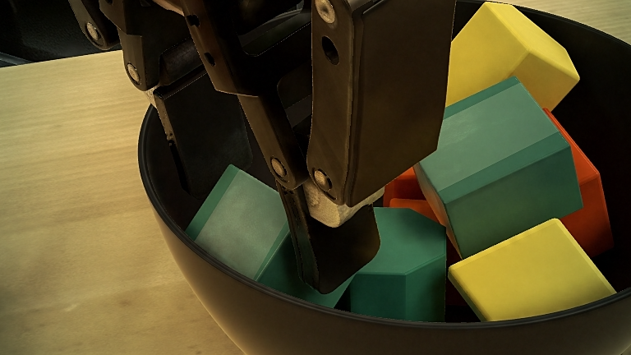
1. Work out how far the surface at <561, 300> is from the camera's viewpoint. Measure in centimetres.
28.6 cm
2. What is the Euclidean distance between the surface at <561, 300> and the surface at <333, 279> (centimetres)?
6.4 cm
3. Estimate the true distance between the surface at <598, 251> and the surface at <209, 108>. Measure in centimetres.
13.8 cm
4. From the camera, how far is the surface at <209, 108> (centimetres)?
29.3 cm
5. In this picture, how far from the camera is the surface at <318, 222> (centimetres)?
25.5 cm
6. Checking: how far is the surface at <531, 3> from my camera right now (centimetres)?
52.2 cm
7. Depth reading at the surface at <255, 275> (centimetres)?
27.1 cm
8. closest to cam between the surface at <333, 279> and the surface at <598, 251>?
the surface at <333, 279>
